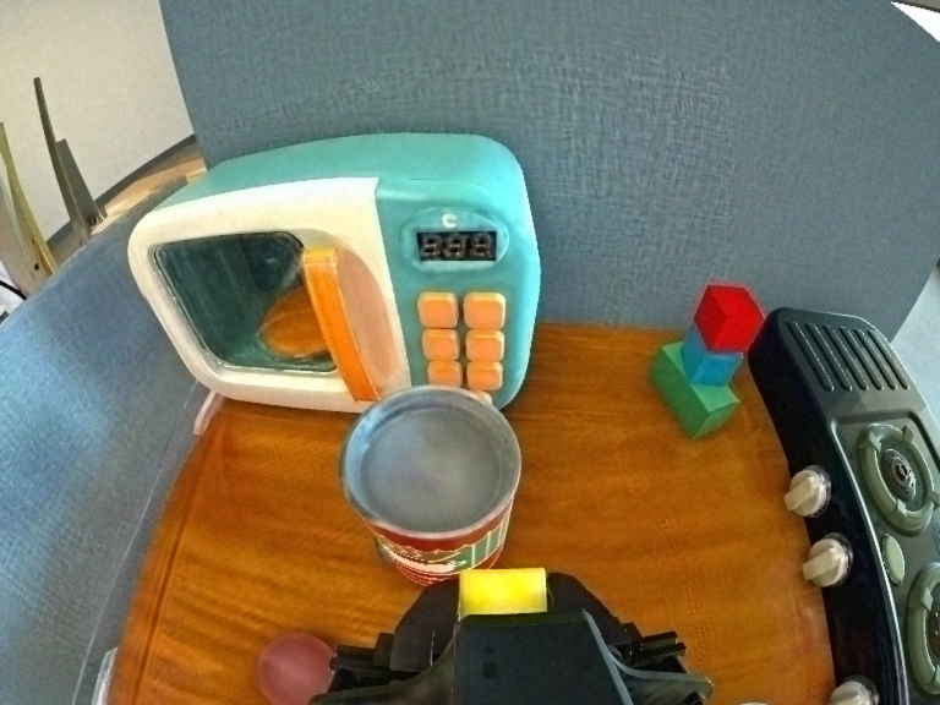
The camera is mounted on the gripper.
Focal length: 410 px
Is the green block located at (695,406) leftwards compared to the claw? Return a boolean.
false

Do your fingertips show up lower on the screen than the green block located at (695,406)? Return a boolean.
True.

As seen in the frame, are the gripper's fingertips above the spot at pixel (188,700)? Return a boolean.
True.

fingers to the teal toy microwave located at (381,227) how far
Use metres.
It's 0.150m.

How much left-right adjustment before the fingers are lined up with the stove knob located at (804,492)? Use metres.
Probably 0.191m right.

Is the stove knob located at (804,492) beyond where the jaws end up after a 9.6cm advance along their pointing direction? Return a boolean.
false

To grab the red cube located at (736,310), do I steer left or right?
Hmm, right.

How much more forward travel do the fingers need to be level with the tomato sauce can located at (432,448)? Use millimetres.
29mm more.

